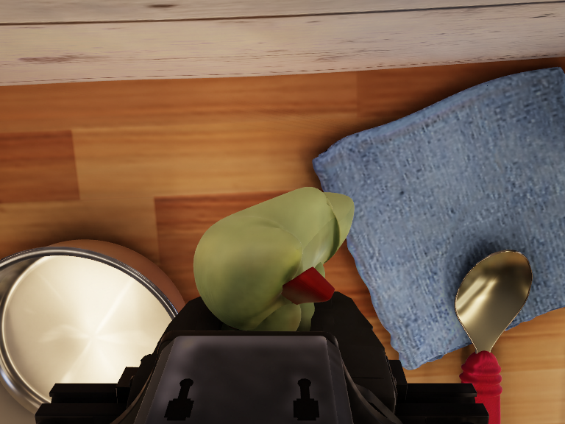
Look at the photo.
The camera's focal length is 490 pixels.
1. What's the depth to the spoon at <505, 274>?
206 millimeters
2. Guess how far the green plush toy at <263, 277> is from the lens.
101 millimeters
3. how far is it the spoon at <505, 274> to the green plush toy at <263, 277>
144 millimeters
4. The point at <15, 224> and the point at <437, 268>: distance?
180 millimeters
5. How far away from the viewer does the point at <414, 129> sit?
196 millimeters
